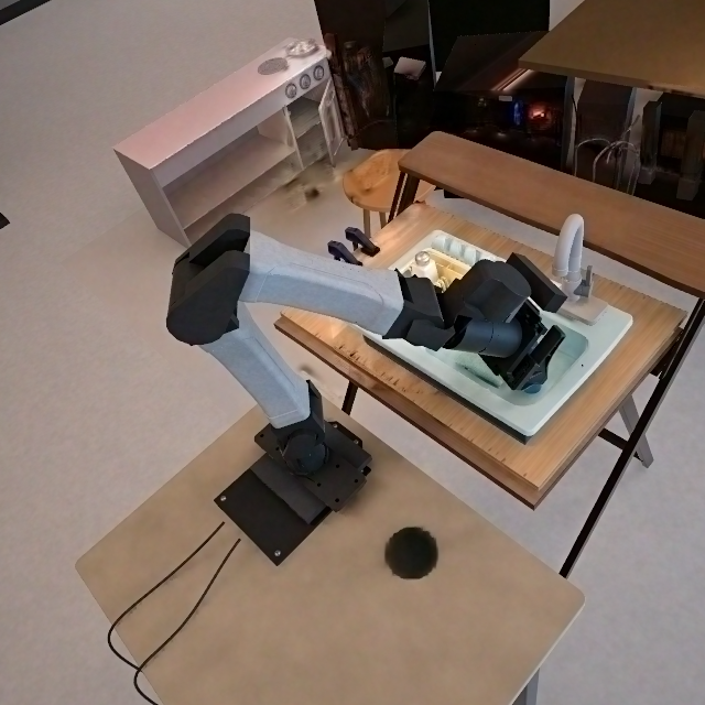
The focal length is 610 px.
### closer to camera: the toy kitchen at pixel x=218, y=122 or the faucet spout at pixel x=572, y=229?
the faucet spout

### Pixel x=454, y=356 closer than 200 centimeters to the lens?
yes

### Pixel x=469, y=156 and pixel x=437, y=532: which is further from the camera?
pixel x=469, y=156

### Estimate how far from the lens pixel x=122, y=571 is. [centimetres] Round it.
approximately 93 centimeters

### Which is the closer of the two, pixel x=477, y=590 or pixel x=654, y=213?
pixel x=477, y=590

